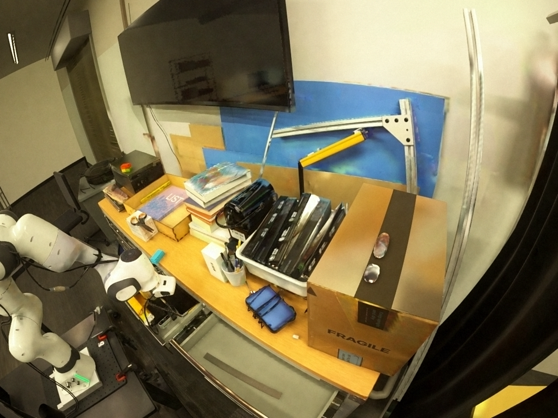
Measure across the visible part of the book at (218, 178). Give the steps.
Physical size ≈ 23.2 cm
Opposite edges: (192, 193), (241, 166)
Size in pixels = √((241 - 192)² + (193 - 166)²) = 56 px
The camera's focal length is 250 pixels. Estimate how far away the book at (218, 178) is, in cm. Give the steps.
Depth = focal length × physical size / size in pixels = 250 × 23.2 / 56 = 103.6 cm
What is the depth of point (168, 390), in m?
1.235
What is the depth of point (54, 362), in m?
0.511
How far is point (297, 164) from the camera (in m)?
1.327
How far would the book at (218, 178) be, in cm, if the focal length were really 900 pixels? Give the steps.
Depth = focal length × physical size / size in pixels = 900 × 23.2 / 56 = 372.9 cm
